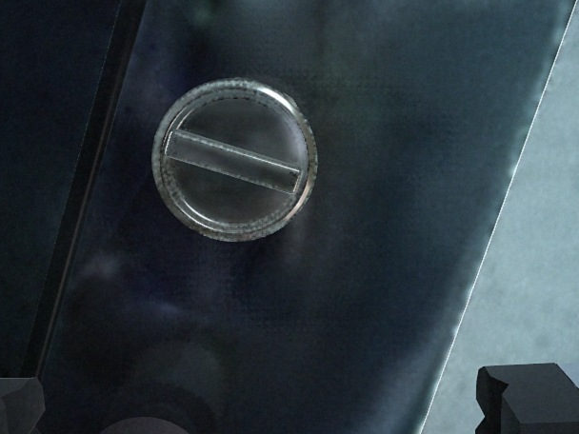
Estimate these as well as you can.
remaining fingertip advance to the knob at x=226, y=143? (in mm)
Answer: 78
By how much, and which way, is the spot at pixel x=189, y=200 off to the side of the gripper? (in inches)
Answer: left: 1
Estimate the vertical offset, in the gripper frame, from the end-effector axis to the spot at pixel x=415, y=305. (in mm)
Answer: down: 31
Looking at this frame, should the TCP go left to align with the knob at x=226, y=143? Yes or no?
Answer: yes
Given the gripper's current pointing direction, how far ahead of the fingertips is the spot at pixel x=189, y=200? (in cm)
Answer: 8
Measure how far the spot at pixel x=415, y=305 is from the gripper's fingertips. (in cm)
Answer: 13
